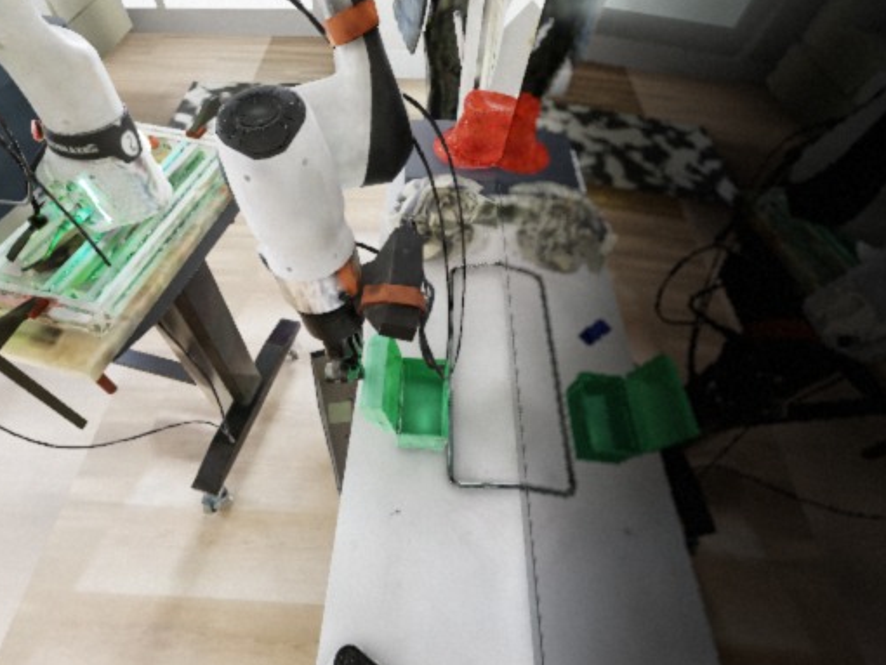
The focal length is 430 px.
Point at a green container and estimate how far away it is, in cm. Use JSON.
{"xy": [396, 389], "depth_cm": 66.1}
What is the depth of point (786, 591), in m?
0.20
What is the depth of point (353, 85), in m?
0.37
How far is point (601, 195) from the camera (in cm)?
43.3
